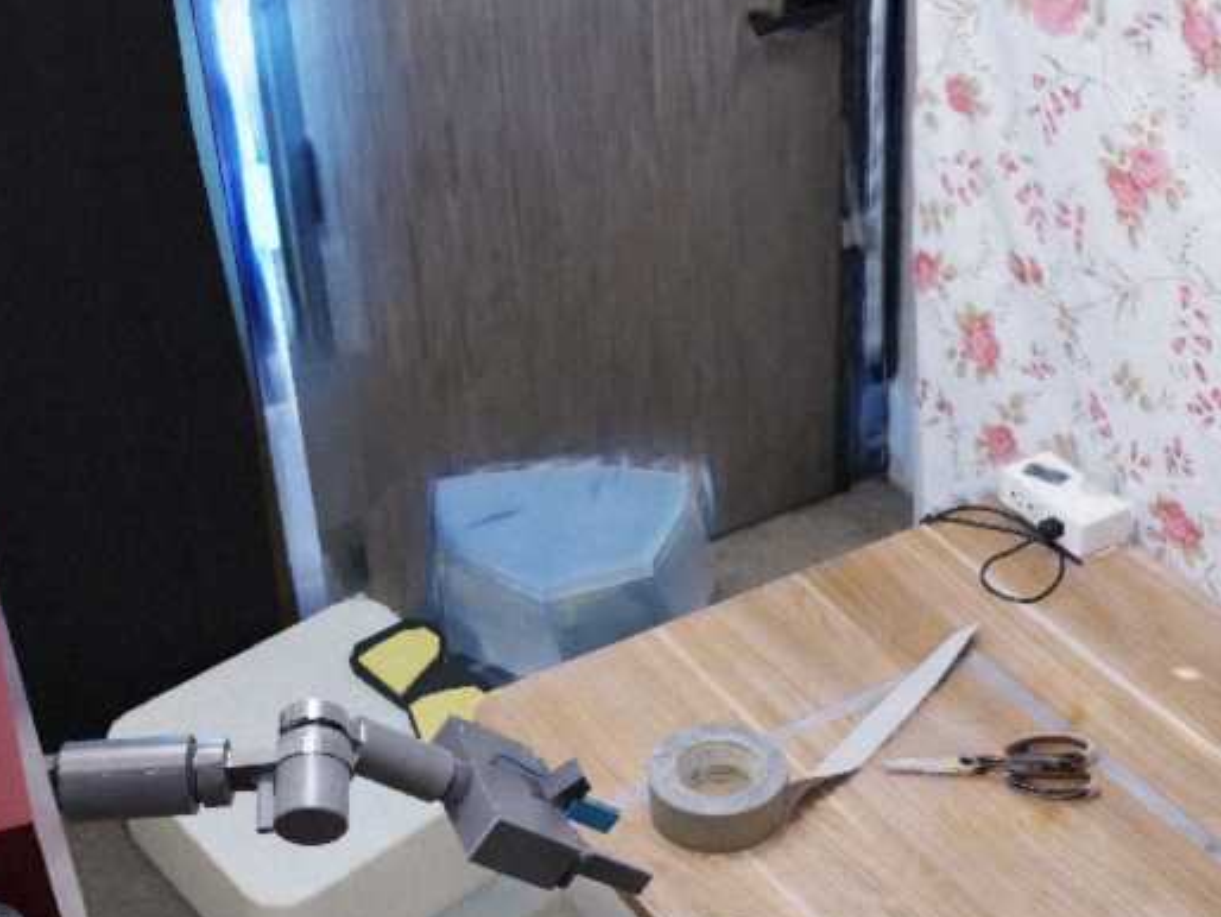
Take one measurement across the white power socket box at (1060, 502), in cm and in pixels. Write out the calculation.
Real span ≈ 15.2 cm
Edge pixels: (1006, 465), (1116, 541)
Apparent span = √((1116 - 1006)² + (541 - 465)²) = 134 px
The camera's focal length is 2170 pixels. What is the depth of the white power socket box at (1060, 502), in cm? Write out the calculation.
Depth = focal length × real span / apparent span = 2170 × 15.2 / 134 = 246.1 cm
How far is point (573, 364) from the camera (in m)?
3.514
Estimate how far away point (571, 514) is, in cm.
321.2
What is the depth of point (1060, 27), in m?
2.136
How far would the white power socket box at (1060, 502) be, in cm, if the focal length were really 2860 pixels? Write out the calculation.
Depth = focal length × real span / apparent span = 2860 × 15.2 / 134 = 324.4 cm
